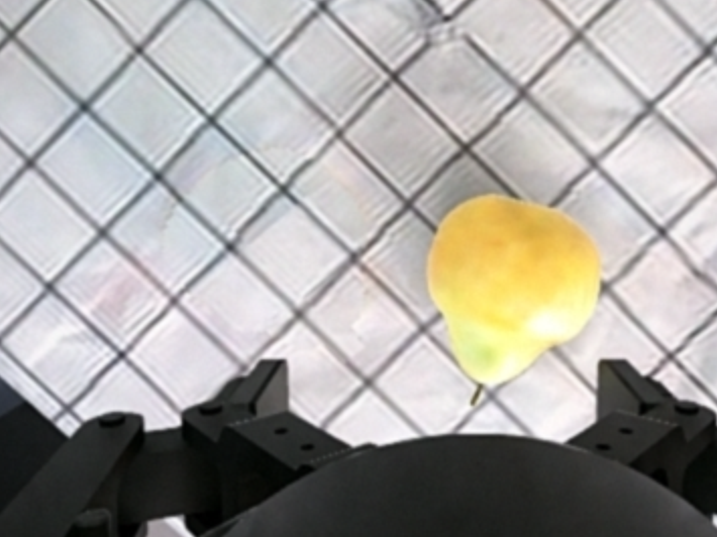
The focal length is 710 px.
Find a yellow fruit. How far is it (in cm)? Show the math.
Location: (530, 265)
Edge pixels: (442, 313), (599, 255)
Span in the image = √((599 − 442)² + (313 − 255)²) = 167 px
True span ≈ 6.9 cm
Distance from the camera = focal length × true span / span in the image = 710 × 6.9 / 167 = 29.3 cm
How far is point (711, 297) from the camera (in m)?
0.346
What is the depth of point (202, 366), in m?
0.348
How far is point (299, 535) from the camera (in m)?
0.061
